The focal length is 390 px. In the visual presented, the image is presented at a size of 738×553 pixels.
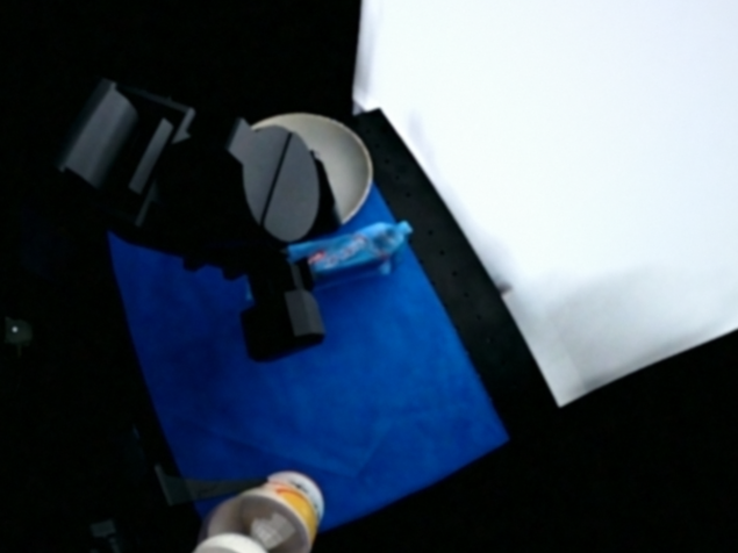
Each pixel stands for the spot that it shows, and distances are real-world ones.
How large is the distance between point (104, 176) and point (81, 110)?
0.036m

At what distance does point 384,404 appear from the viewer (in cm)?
40.3

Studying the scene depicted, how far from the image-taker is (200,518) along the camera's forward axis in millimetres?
347

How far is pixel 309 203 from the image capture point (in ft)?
0.640

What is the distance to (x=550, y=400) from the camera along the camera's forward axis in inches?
16.13

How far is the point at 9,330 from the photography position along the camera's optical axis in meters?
0.640

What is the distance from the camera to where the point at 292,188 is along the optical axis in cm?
18.1

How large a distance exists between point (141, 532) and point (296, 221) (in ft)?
0.682

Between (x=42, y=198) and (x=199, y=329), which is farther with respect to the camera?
(x=199, y=329)

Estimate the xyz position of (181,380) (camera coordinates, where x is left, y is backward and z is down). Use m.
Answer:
(0.210, -0.400, 0.121)

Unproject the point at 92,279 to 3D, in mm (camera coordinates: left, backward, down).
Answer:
(373, -438, 9)

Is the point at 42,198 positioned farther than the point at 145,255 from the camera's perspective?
No

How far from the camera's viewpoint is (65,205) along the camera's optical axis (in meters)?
0.148

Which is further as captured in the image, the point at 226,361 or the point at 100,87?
the point at 226,361

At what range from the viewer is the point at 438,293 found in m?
0.452

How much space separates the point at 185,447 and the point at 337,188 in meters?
0.366

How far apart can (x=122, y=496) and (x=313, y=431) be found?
0.404 metres

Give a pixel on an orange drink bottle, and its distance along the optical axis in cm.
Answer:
[265, 512], 18.4 cm
